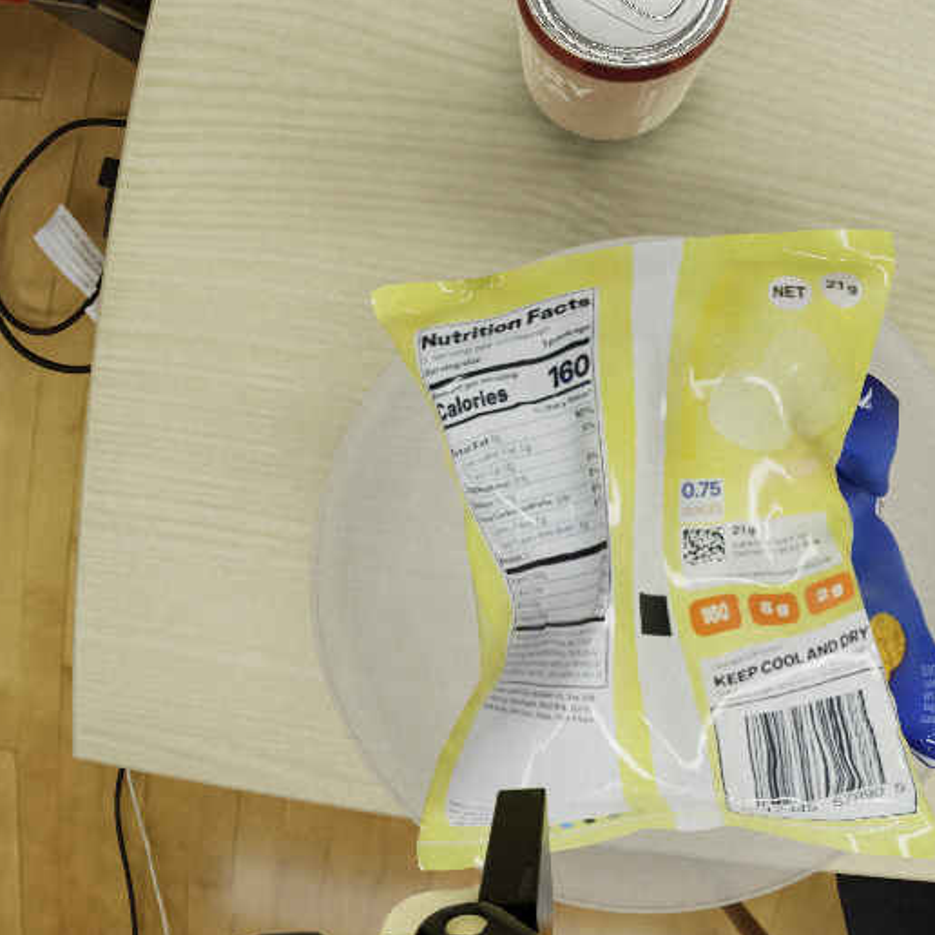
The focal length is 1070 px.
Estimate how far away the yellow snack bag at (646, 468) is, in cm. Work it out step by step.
True size ≈ 14.2 cm
Endpoints: (630, 244), (674, 829)
Apparent size = √((674 − 630)² + (829 − 244)²) = 587 px
Distance = focal length × true size / apparent size = 1070 × 14.2 / 587 = 25.9 cm
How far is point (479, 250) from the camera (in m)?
0.353
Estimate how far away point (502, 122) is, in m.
0.342
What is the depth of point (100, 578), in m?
0.374
